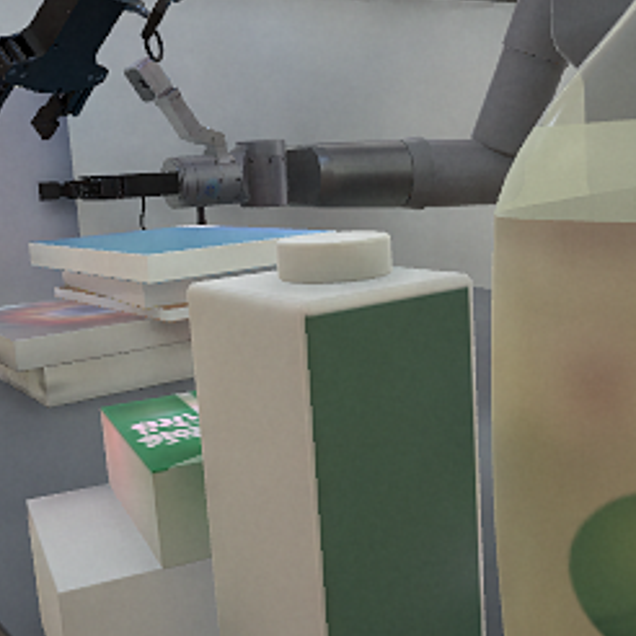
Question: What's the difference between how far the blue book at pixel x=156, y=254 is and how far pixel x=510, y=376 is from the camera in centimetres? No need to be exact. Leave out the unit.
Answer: 51

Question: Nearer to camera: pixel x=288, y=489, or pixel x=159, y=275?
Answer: pixel x=288, y=489

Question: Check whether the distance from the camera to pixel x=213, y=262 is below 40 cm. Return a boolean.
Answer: false

